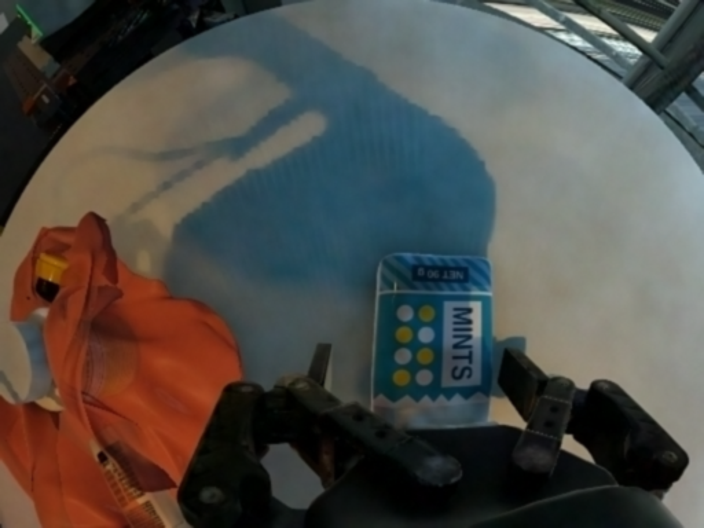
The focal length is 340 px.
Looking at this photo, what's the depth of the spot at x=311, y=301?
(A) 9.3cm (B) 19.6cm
(B)
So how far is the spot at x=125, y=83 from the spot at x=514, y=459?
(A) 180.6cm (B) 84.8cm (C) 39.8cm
(C)
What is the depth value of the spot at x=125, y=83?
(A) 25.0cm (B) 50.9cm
(A)
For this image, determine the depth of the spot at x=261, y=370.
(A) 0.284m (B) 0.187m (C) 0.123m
(B)
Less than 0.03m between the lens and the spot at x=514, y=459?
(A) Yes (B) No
(B)
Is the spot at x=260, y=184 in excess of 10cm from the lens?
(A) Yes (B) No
(A)
